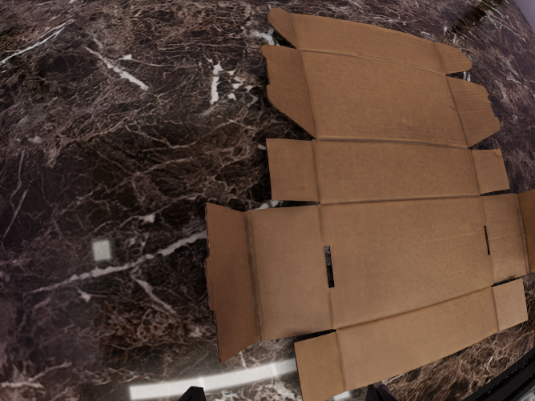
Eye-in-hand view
(1) Does the brown cardboard box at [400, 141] lie left or right of the jaws?
(A) right (B) left
Solution: A
(2) Left of the end effector or right of it, where's the surface at [184, 334]?
(A) right (B) left
Solution: B
(3) If I'm the end effector, what's the offset to the surface at [86, 246] from my fingertips?
(A) right 0.136 m / up 0.011 m / forward 0.094 m (B) left 0.136 m / up 0.011 m / forward 0.094 m
Solution: B
(4) How much reach is still needed along the approach axis to get level with the brown cardboard box?
(A) 0.085 m (B) 0.187 m
Solution: B
(5) How far forward until the jaws are level with the surface at [184, 334]?
(A) 0.081 m (B) 0.237 m (C) 0.138 m (D) 0.406 m
Solution: A
